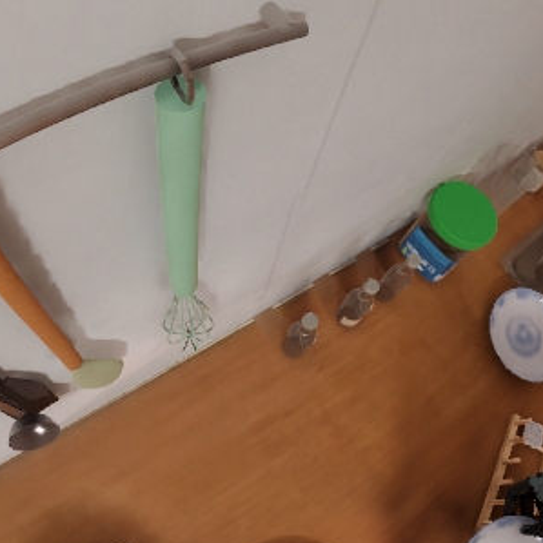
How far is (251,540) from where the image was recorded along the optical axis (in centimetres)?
69.4

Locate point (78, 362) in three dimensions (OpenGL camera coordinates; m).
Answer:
(-0.197, -0.092, -0.458)

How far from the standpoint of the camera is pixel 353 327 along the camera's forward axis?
87.0 centimetres

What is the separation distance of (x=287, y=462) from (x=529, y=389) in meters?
0.51

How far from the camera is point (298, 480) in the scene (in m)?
0.74

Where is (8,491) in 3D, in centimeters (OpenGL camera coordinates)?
(-44.8, -36.2, -66.7)

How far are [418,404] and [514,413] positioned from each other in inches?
8.40

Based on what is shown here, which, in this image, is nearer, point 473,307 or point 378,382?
point 378,382

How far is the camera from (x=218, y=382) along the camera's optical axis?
2.618ft

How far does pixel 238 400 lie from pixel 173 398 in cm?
11.0

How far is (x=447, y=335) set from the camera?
0.89 metres

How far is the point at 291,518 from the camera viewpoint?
2.352 feet

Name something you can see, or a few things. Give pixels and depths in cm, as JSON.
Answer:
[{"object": "tall clear glass vase", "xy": [494, 180], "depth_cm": 83.6}, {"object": "hanging green whisk", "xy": [178, 197], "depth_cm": 30.3}]

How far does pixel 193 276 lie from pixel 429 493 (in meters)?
0.61

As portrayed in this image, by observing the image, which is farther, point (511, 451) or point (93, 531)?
point (511, 451)

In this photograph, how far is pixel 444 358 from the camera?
866 mm

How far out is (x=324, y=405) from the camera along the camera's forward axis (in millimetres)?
804

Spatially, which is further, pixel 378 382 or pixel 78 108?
pixel 378 382
